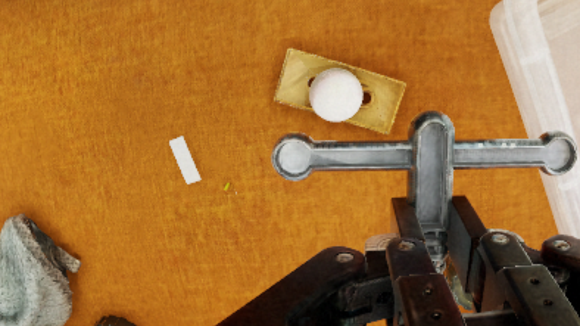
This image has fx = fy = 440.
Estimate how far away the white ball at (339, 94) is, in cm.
29.1
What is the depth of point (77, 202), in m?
0.337
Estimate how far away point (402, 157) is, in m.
0.158
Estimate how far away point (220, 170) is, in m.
0.335
